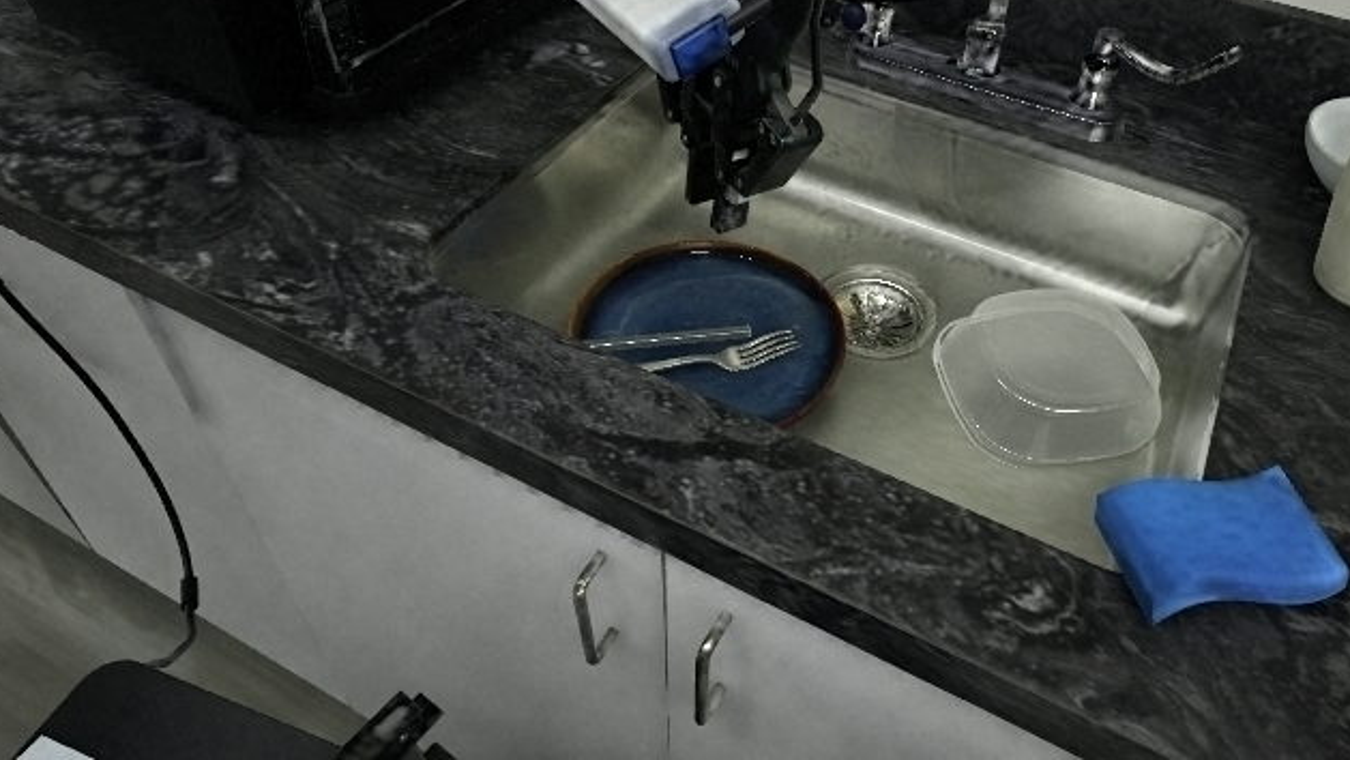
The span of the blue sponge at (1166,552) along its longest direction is 0.116 m.
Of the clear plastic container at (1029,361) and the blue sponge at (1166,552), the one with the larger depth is the clear plastic container.
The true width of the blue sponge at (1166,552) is 0.067 m.
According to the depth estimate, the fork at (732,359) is 0.785 m from the camera.
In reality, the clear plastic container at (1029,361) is 0.171 m wide.
